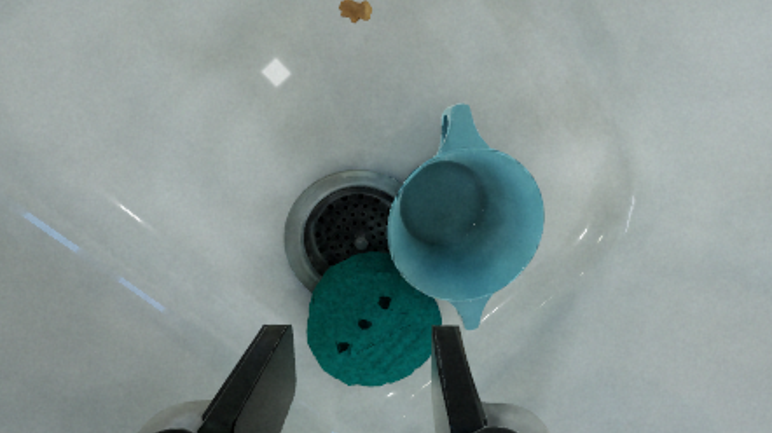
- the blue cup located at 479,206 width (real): 0.101 meters
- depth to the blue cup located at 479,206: 0.286 meters
